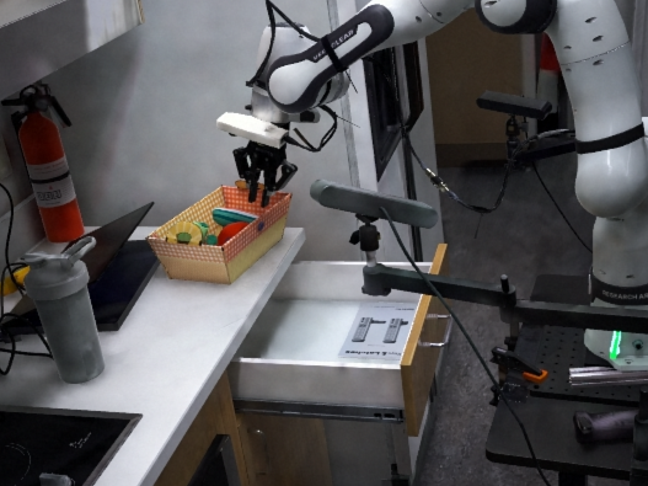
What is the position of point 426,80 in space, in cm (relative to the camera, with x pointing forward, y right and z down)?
(254.4, 29.3, -46.6)

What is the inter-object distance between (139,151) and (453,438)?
1.251 metres

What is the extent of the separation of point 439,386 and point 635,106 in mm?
1600

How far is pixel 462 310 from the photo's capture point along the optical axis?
324.8cm

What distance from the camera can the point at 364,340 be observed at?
180.0cm

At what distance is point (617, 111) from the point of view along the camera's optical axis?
1348mm

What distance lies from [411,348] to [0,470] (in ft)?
2.231

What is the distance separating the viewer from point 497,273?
11.369ft

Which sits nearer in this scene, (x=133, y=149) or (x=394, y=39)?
(x=394, y=39)

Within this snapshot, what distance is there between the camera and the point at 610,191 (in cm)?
133.0

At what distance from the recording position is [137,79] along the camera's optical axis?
1.978m

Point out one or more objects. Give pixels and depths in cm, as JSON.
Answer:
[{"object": "shaker bottle", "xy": [69, 348], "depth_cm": 145.8}, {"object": "fire extinguisher", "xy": [42, 172], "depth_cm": 195.8}]

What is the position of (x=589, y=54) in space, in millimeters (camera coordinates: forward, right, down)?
(1336, 402, -284)

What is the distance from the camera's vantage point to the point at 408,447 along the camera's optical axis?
2.255m

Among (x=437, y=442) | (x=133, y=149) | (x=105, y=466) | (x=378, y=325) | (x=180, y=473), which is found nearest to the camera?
(x=105, y=466)

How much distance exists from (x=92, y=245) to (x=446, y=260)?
0.768 metres

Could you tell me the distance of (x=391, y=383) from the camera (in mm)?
1553

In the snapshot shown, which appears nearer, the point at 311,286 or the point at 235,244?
the point at 235,244
